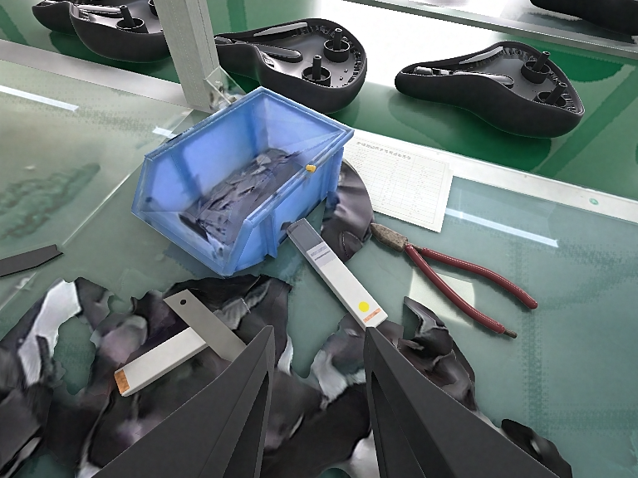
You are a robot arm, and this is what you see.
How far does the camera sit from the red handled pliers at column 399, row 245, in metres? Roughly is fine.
Maybe 0.28 m.
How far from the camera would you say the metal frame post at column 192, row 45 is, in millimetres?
326 mm or so.
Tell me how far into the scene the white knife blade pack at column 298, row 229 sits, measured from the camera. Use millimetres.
It's about 281 mm away.
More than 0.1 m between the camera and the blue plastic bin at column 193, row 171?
Yes
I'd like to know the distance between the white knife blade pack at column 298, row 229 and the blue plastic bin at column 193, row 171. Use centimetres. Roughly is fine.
It's about 11 cm.
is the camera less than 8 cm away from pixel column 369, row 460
No
